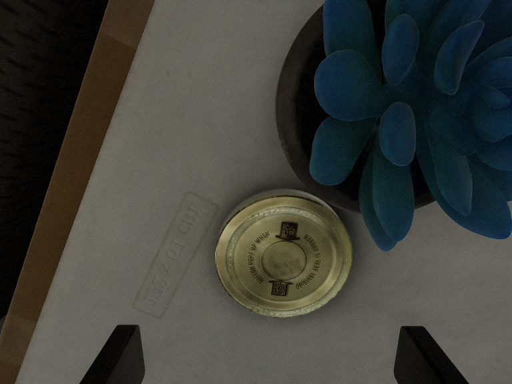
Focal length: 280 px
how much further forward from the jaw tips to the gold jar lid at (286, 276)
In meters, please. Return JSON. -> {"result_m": 0.03}
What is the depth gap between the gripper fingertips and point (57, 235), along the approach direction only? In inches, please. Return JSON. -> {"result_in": 3}
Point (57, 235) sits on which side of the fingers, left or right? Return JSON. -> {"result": "left"}
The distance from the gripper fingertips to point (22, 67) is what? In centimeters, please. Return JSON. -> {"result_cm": 21}
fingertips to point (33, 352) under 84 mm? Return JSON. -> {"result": false}
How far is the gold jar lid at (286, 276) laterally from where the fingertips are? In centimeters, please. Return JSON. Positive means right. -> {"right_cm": 1}
